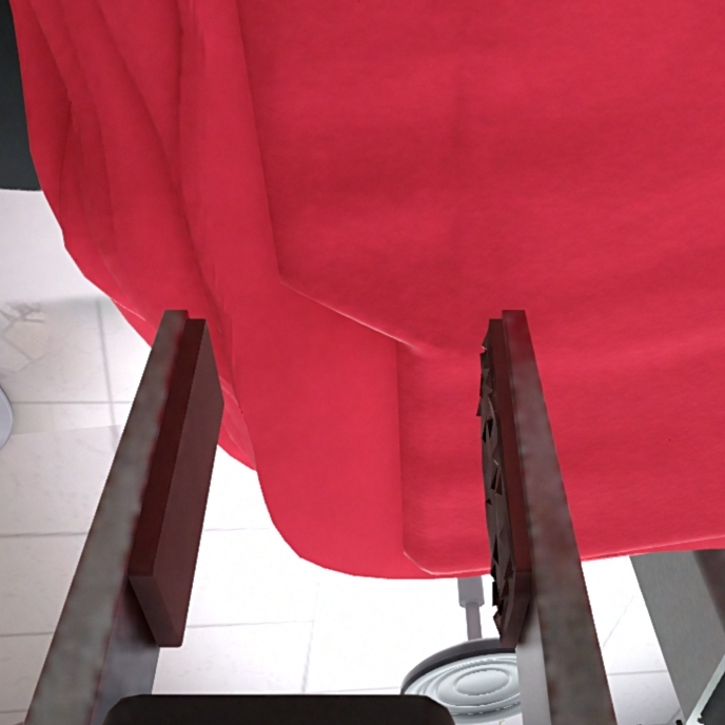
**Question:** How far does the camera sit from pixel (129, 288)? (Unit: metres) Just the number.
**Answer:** 0.232

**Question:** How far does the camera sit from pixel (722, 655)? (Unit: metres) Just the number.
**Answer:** 0.536

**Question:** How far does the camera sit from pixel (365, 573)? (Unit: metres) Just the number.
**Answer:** 0.299

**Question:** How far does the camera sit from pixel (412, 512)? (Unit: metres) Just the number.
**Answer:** 0.268

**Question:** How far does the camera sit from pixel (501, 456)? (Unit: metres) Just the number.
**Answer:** 0.118

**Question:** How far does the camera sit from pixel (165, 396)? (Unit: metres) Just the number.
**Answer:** 0.125

